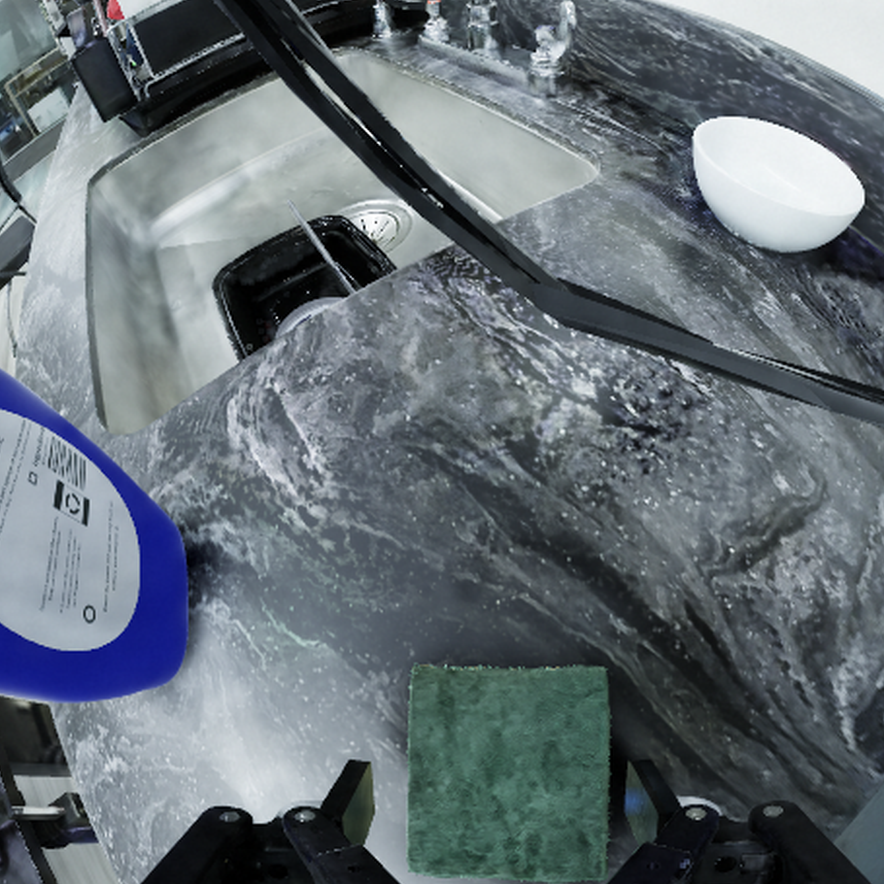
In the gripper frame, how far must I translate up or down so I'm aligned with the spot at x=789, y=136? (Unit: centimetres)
Shift 35 centimetres up.
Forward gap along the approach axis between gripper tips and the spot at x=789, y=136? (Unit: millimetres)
Still 77 millimetres.
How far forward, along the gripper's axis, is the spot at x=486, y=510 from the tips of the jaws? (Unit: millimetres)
49 millimetres ahead.
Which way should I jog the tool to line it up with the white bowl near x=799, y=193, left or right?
Hmm, right.
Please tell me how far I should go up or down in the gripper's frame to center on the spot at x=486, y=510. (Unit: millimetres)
The gripper should go 94 millimetres up.
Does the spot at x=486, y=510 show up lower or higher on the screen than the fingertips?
In the photo, the spot at x=486, y=510 appears higher than the fingertips.
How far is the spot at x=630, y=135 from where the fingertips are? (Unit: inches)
17 inches.
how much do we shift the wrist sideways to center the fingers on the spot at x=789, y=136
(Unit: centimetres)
21 centimetres to the right, roughly.
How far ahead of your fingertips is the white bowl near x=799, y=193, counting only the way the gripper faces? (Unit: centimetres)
10 centimetres from the fingertips.
